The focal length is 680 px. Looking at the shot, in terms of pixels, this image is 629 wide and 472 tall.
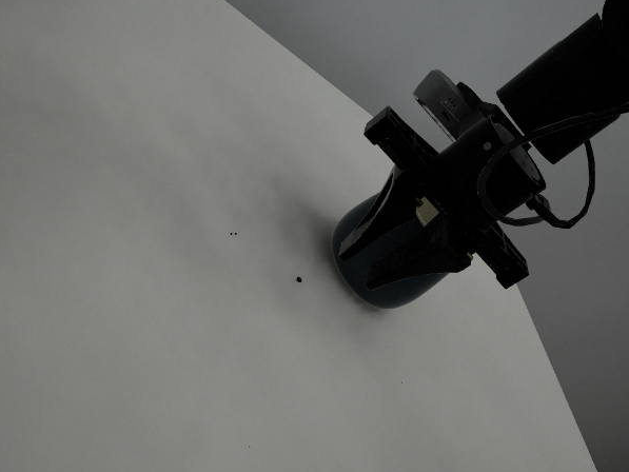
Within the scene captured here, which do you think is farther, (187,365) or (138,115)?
(138,115)

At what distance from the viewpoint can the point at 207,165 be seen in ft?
1.635

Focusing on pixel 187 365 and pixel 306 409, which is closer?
pixel 187 365

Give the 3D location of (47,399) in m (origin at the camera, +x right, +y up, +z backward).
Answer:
(-0.116, -0.072, -0.296)

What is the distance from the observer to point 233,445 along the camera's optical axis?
363 mm

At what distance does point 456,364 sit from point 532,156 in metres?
0.532

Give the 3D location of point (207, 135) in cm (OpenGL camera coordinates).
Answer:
(-8.3, 7.7, -52.2)

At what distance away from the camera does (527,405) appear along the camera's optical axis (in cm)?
70.6

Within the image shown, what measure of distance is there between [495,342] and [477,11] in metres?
0.404

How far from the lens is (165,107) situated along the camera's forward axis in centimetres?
50.0

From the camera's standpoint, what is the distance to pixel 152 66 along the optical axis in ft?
1.699

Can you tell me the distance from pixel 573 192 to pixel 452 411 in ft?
2.276

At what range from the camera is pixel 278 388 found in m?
0.418

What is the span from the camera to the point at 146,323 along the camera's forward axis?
1.199ft

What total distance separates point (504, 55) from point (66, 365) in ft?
2.447

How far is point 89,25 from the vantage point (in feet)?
1.589

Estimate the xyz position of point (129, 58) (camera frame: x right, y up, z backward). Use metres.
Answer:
(-0.136, 0.130, -0.500)

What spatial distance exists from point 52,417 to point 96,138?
0.190 metres

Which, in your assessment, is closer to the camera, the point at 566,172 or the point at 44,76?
the point at 44,76

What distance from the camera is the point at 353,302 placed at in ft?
1.801

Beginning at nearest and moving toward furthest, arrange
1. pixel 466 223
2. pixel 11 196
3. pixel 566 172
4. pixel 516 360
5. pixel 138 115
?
pixel 11 196 → pixel 466 223 → pixel 138 115 → pixel 516 360 → pixel 566 172

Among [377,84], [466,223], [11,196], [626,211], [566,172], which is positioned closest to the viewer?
[11,196]

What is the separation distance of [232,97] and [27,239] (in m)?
0.290
